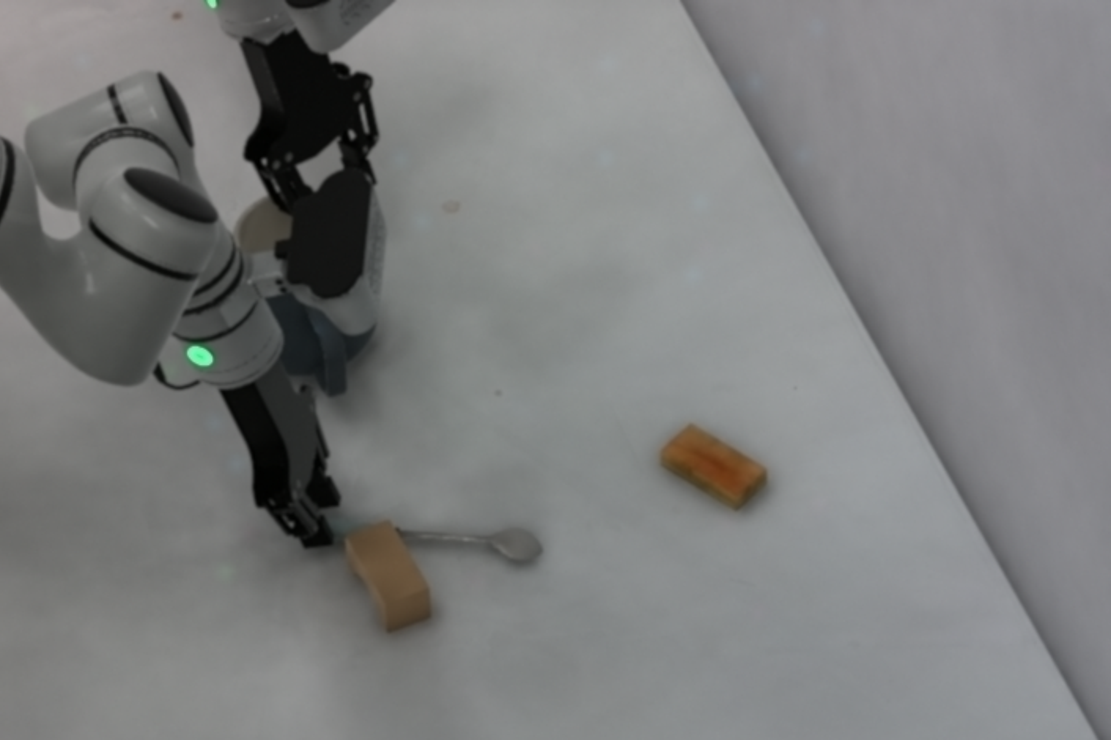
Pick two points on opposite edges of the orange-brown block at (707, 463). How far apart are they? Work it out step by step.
Real size ~ 6.1 cm
Edge pixels: (670, 440), (756, 493)
Size in the image = sqrt((756 - 670)**2 + (493 - 440)**2) = 101 px
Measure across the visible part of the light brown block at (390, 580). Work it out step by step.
Real size ~ 6.6 cm
Edge pixels: (360, 529), (416, 623)
Size in the image = sqrt((416 - 360)**2 + (623 - 529)**2) = 109 px
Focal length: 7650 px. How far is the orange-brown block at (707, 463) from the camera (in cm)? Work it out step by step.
Distance from the camera = focal length * real size / size in the image = 7650 * 6.1 / 101 = 462.0 cm
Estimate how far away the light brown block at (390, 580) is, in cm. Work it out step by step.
Distance from the camera = focal length * real size / size in the image = 7650 * 6.6 / 109 = 463.2 cm
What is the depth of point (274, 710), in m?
4.453
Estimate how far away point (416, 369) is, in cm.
462.1
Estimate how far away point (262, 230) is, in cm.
463.0
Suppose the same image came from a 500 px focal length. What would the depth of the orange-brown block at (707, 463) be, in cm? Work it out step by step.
Distance from the camera = focal length * real size / size in the image = 500 * 6.1 / 101 = 30.2 cm
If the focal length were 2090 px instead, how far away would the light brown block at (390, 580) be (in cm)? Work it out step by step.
Distance from the camera = focal length * real size / size in the image = 2090 * 6.6 / 109 = 126.6 cm
